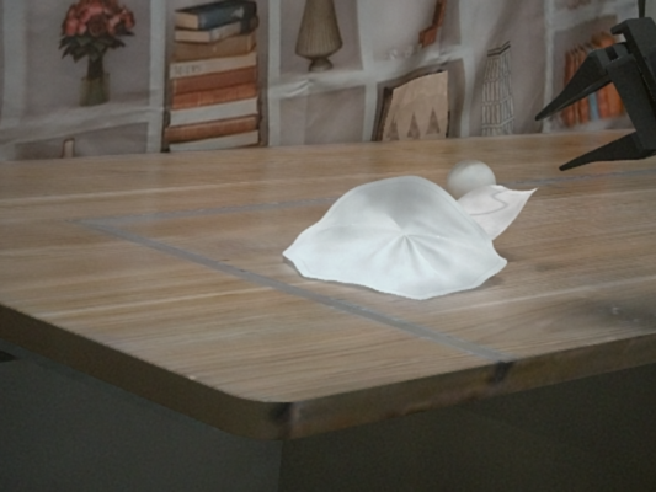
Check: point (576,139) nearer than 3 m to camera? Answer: Yes
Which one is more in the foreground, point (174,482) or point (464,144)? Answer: Point (464,144)
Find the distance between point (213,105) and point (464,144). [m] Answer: 0.38 m
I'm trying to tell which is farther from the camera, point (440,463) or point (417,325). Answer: Point (440,463)
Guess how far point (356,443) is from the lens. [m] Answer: 3.06 m
